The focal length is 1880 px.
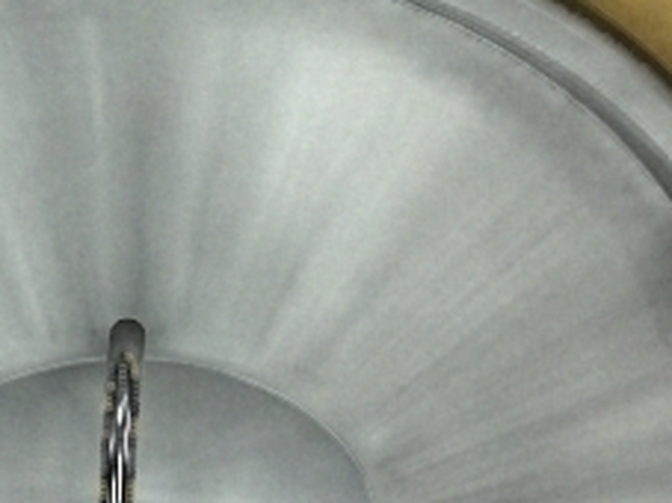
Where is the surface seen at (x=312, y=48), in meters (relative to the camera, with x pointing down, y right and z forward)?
(-0.015, -0.002, 0.140)

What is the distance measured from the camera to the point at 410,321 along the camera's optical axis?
0.152 m

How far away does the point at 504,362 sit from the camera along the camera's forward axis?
0.513 ft

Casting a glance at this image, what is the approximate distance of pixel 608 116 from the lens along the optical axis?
0.145 meters

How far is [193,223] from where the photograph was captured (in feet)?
0.474

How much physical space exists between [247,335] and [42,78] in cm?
2.6

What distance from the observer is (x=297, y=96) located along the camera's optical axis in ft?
0.464

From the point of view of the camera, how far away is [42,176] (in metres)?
0.142

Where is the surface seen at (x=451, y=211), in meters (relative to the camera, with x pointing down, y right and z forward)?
(-0.003, 0.009, 0.148)

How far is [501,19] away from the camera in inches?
5.39

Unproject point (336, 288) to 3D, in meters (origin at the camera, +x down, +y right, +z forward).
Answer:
(0.003, 0.000, 0.149)

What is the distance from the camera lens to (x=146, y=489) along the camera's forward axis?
167 millimetres

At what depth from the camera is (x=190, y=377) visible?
0.152 metres
